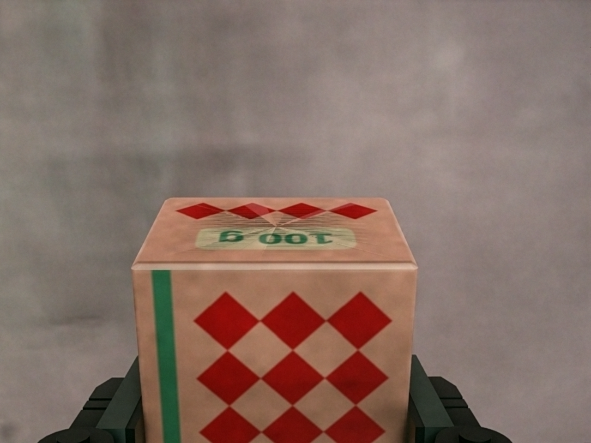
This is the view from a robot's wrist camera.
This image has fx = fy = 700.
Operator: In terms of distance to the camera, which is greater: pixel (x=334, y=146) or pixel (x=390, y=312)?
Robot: pixel (x=334, y=146)
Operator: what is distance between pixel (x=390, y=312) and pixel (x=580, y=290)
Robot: approx. 17.8 cm
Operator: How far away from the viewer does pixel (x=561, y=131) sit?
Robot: approx. 23.2 cm
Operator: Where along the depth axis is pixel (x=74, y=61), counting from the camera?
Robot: approx. 21.6 cm
